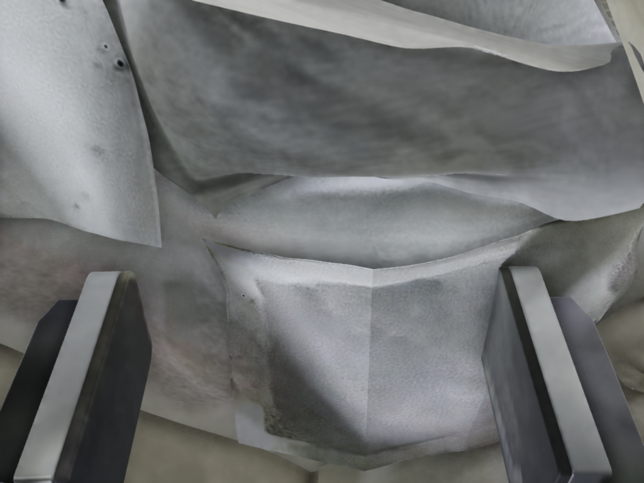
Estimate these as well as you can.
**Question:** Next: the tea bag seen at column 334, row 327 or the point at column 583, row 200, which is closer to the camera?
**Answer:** The point at column 583, row 200

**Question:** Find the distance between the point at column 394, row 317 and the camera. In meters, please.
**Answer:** 0.106 m

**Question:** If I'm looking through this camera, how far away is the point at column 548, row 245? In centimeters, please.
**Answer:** 10.7 cm

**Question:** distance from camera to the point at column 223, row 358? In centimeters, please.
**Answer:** 12.7 cm

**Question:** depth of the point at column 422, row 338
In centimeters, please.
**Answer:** 11.0 cm

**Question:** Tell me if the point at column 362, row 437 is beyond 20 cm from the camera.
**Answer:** No

